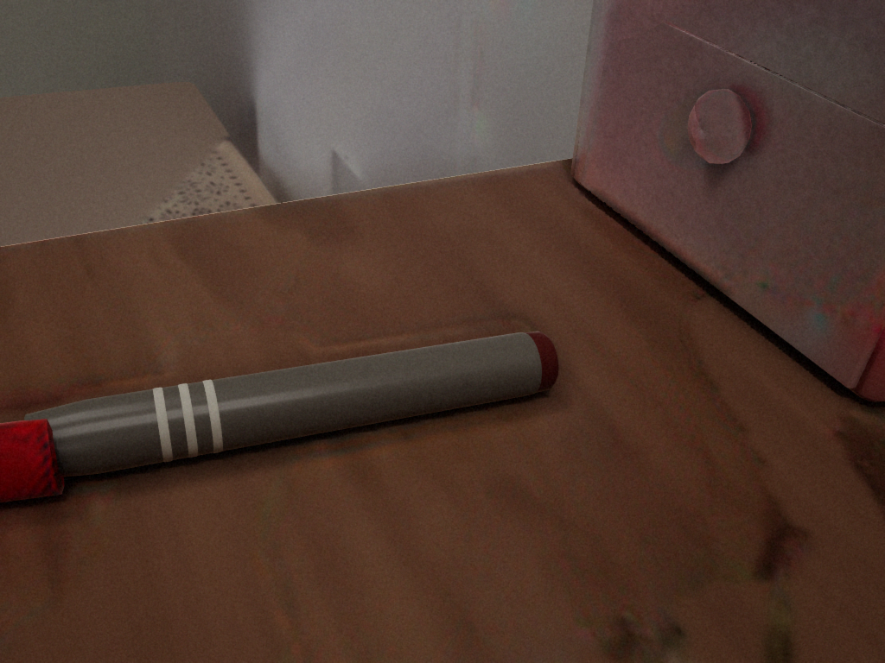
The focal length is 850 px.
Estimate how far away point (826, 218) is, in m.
0.166
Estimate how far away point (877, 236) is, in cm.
15.7
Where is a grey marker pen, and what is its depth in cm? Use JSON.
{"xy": [281, 393], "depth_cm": 14.2}
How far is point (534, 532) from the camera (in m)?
0.137
